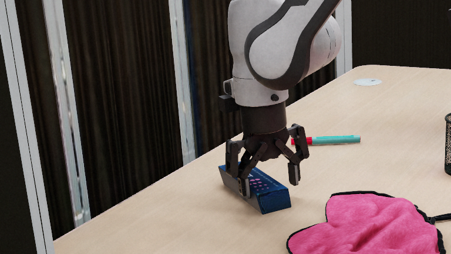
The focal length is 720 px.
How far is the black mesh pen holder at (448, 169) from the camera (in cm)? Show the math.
Actual size ≈ 10.8 cm
Edges: (447, 114), (447, 173)
Size in the image = 173 - 114 = 59 px
Depth = focal length × actual size / size in the image = 720 × 10.8 / 59 = 131.8 cm
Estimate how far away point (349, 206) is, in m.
1.140
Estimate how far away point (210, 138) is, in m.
2.127
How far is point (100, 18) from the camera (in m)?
1.691
